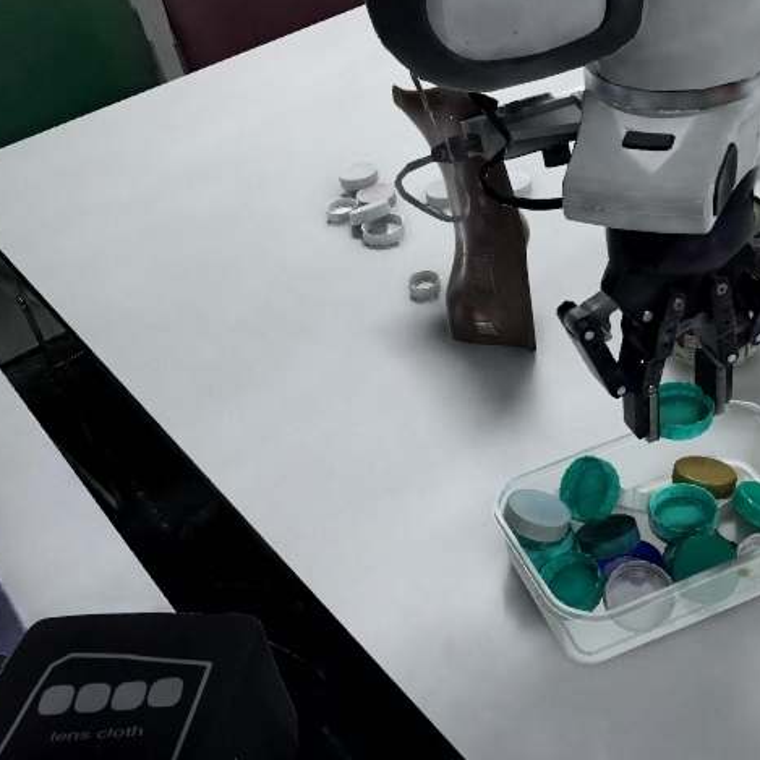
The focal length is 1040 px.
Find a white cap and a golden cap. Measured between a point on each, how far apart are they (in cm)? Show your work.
White cap: at (550, 524), depth ~ 60.1 cm
Golden cap: at (695, 473), depth ~ 64.7 cm
Difference across the image ~ 9.9 cm
Depth difference = 64.7 - 60.1 = 4.6 cm
Straight-line distance = sqrt(difference across the image**2 + depth difference**2) = sqrt(9.9**2 + 4.6**2) = 10.9 cm
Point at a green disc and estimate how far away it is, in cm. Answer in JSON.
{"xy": [674, 397], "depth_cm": 62.1}
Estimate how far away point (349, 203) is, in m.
1.022
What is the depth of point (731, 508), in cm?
64.3
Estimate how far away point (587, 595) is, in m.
0.601
